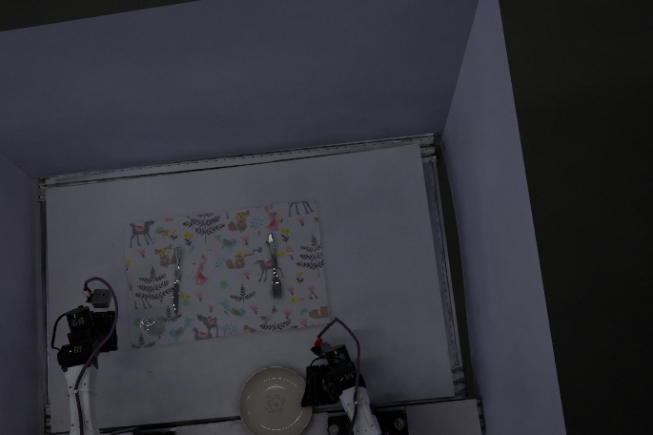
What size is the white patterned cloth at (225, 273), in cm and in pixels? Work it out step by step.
Real size ≈ 55.2 cm
Edge pixels: (128, 286), (322, 261)
Apparent size = √((322 - 128)² + (286 - 261)²) = 196 px
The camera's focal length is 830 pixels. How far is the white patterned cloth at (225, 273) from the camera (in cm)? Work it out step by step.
Distance = focal length × real size / apparent size = 830 × 55.2 / 196 = 233.8 cm
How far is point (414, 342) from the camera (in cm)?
222.1
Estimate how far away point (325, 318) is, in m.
2.253
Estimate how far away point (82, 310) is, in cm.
195.2
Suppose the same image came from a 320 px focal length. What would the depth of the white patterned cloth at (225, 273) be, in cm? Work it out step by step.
Distance = focal length × real size / apparent size = 320 × 55.2 / 196 = 90.1 cm
